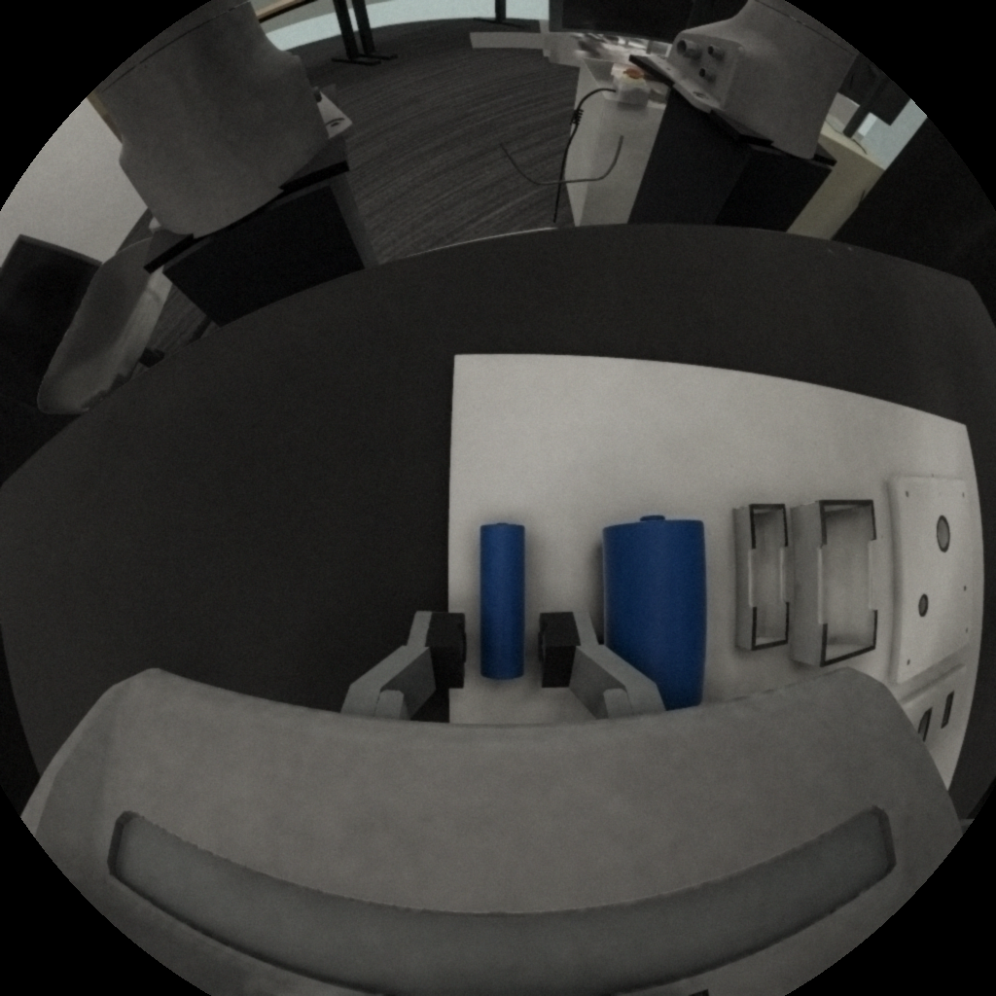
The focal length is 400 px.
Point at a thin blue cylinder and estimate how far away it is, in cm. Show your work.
Location: (510, 540)
Endpoints: (502, 523), (502, 679)
Apparent size = 679 − 523 = 156 px
True size ≈ 5.0 cm
Distance = focal length × true size ÷ apparent size = 400 × 5.0 ÷ 156 = 12.8 cm
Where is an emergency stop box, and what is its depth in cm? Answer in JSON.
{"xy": [632, 85], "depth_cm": 47.7}
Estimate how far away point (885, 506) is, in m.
0.137
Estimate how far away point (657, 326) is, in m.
0.162
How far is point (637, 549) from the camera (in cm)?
10.7
